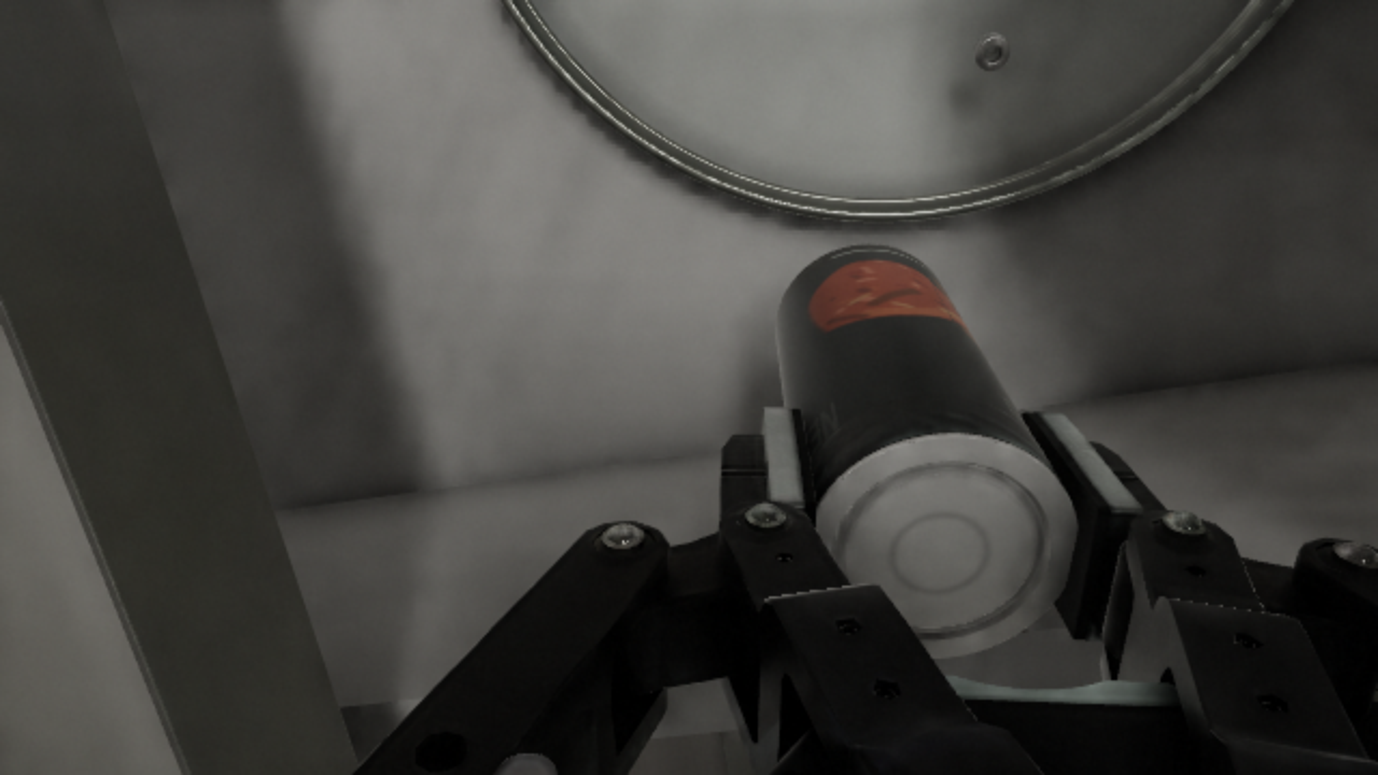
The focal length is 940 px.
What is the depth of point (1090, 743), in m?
0.088
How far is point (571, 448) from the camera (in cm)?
31.2
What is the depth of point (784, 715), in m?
0.099
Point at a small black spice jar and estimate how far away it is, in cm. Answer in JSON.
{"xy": [838, 369], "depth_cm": 16.0}
